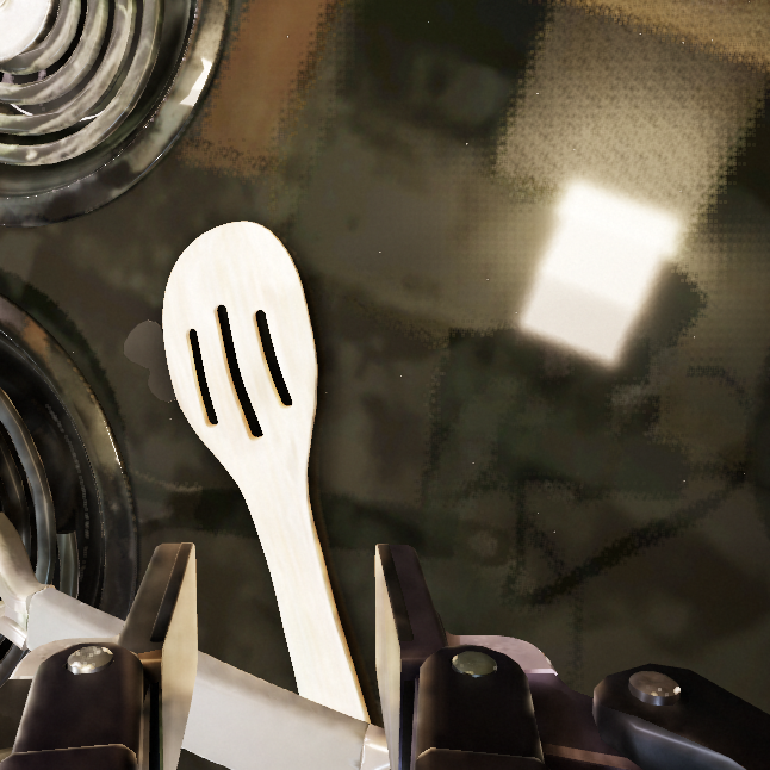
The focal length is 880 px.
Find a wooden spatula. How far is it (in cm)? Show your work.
Position in the image: (259, 275)
Endpoints: (220, 226), (295, 680)
Size in the image = √((295 − 220)² + (680 − 226)²) = 460 px
Actual size ≈ 17.2 cm
Distance = focal length × actual size / size in the image = 880 × 17.2 / 460 = 32.9 cm
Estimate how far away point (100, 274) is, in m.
0.354
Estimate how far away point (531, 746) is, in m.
0.082
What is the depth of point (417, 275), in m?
0.316
